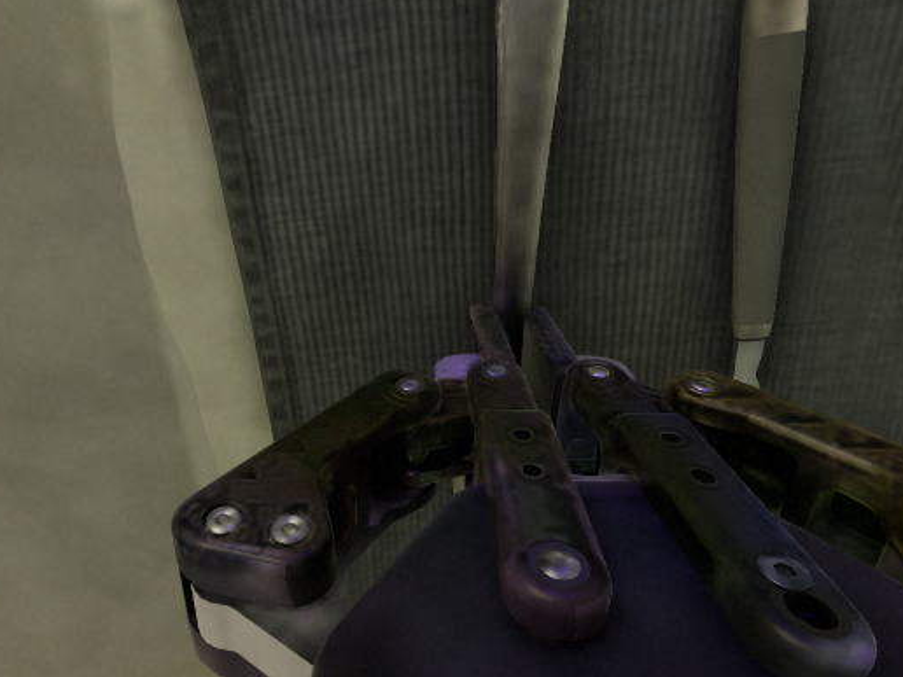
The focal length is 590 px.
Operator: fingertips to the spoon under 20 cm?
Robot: Yes
